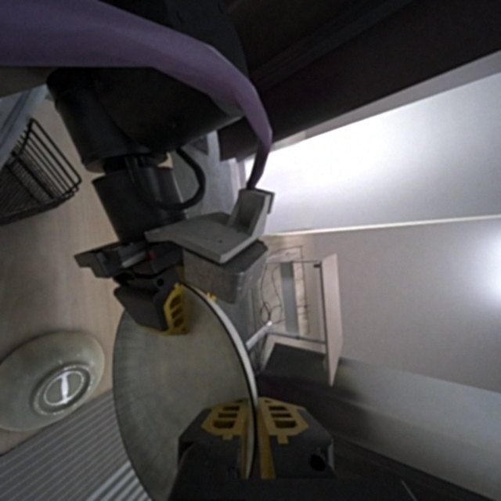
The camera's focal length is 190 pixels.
1. How much distance separates the camera from the round ceramic container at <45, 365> (cm)?
24.0cm
2. Is the gripper to the left of the round ceramic container in the image?
nope
3. How far forward along the gripper's pointing direction does the black wire basket at <23, 211> sit relative to the gripper's fingertips (cm)?
5.2cm
4. Relative to the hand, does the black wire basket at <23, 211> fall on the left or right?
left
5. How far vertically does the black wire basket at <23, 211> sit from the gripper's forward line, in the gripper's own frame (cm)?
up by 15.6cm
